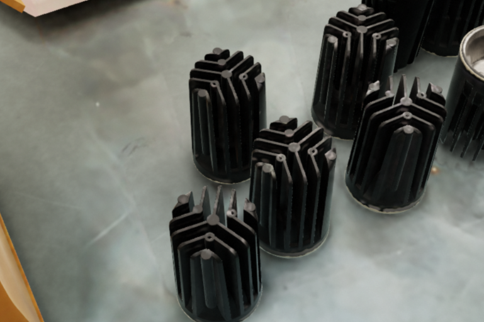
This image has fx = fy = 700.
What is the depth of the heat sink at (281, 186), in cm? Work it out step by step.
Physical size ≈ 4.5 cm
Opposite edges: (250, 183), (332, 191)
Size in pixels = √((332 - 250)² + (191 - 183)²) = 82 px
Distance from the camera = focal length · physical size / size in pixels = 700 · 4.5 / 82 = 38.4 cm
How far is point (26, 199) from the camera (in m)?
0.446
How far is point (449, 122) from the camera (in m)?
0.429
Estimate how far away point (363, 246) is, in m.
0.412
